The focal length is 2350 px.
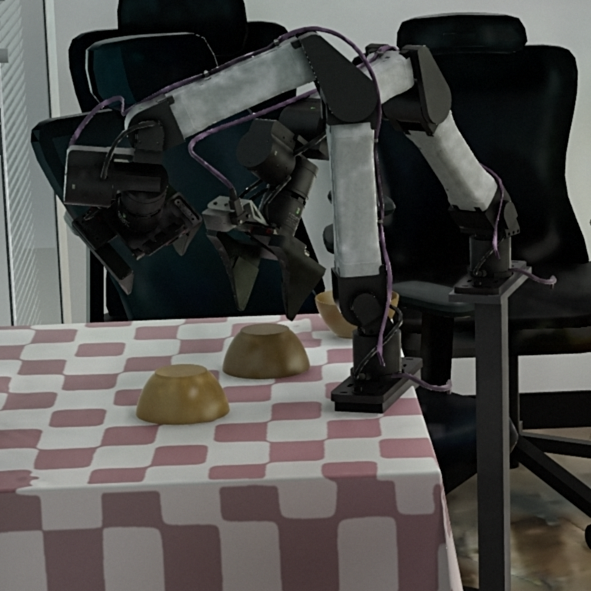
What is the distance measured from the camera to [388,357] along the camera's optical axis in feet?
9.80

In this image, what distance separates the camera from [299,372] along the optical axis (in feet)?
10.29

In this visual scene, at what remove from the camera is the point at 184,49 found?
4399mm

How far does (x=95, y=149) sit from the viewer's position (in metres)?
2.91

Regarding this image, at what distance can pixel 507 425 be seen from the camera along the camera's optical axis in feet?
11.98

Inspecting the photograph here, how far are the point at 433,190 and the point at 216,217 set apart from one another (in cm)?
200.8

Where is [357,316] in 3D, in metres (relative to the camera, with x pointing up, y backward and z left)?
(-0.027, -2.958, -0.078)

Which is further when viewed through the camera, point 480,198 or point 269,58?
point 480,198

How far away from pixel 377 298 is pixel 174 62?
5.003 feet

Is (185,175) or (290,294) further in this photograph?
(185,175)

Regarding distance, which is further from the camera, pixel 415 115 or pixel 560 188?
pixel 560 188

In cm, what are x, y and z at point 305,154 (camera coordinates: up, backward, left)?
(19.0, -316.4, -1.3)

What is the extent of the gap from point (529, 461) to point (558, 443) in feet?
0.42

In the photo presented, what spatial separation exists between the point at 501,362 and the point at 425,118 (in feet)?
1.51

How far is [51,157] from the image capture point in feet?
13.93

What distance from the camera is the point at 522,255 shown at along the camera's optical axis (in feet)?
16.30

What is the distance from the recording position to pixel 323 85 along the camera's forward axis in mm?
2889

